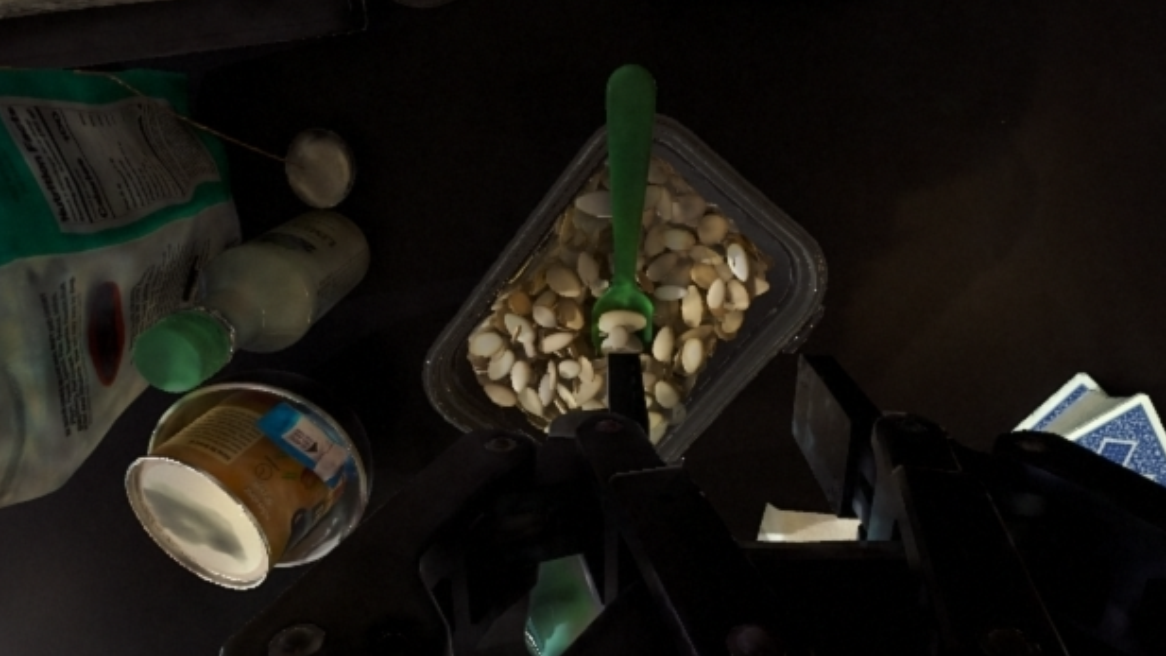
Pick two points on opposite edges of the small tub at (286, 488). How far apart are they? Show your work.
Actual span ~ 8.0 cm
Edge pixels: (192, 423), (283, 555)
Span in pixels = sqrt((283 - 192)**2 + (555 - 423)**2) = 160 px
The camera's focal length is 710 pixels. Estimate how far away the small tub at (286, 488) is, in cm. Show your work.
Distance = focal length * actual span / span in pixels = 710 * 8.0 / 160 = 35.5 cm
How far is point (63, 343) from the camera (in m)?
0.256
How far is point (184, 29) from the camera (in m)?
0.325
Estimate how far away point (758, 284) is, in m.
0.368
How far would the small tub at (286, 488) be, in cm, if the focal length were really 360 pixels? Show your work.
Distance = focal length * actual span / span in pixels = 360 * 8.0 / 160 = 18.0 cm
